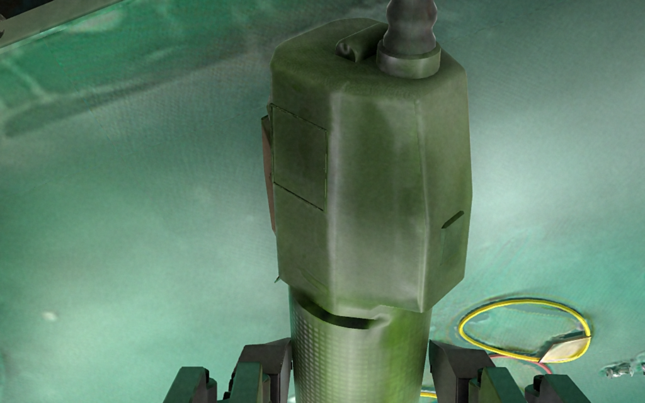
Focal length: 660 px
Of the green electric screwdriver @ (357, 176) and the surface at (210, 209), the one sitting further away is the surface at (210, 209).
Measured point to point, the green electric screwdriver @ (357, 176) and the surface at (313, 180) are 1.2 centimeters apart.
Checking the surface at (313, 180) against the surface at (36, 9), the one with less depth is the surface at (313, 180).
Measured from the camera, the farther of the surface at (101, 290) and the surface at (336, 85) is the surface at (101, 290).
